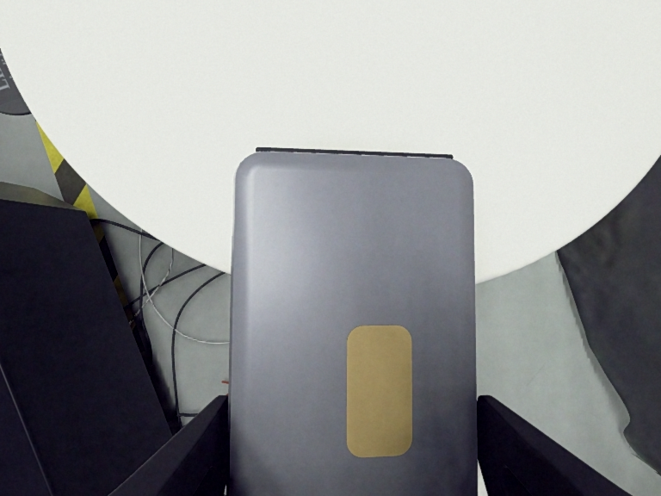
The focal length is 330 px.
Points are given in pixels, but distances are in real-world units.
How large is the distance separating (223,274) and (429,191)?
0.538 metres

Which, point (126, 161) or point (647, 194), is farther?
point (647, 194)

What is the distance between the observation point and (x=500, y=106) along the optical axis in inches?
5.17

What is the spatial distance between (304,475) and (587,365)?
2.384 feet

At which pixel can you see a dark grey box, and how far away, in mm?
(355,356), 79 mm

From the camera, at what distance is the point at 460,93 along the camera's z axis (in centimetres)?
13.0

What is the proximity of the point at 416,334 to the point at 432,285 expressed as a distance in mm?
13

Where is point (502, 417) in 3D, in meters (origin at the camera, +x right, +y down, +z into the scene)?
(0.038, 0.037, 0.072)

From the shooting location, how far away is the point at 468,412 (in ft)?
0.266

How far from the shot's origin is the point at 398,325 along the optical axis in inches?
3.15

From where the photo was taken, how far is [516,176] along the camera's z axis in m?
0.131

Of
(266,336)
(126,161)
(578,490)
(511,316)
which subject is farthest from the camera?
(511,316)

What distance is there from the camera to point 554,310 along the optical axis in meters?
0.597

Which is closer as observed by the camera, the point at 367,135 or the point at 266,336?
the point at 266,336

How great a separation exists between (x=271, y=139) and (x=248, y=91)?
2.1 centimetres

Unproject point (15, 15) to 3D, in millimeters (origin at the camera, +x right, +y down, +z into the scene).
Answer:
(-120, -89, 125)

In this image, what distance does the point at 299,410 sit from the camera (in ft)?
0.253

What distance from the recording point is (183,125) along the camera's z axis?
12.5 centimetres
